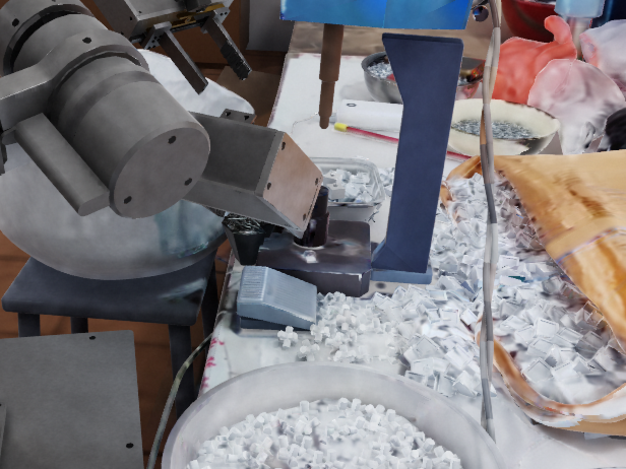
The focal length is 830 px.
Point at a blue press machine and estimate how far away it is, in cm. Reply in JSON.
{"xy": [424, 71], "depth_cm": 79.0}
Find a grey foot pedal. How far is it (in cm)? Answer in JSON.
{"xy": [261, 309], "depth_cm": 80.3}
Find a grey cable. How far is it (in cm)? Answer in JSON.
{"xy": [490, 72], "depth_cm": 73.3}
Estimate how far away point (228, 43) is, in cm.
103.3
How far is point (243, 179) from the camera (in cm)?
52.0
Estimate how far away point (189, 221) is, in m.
1.247
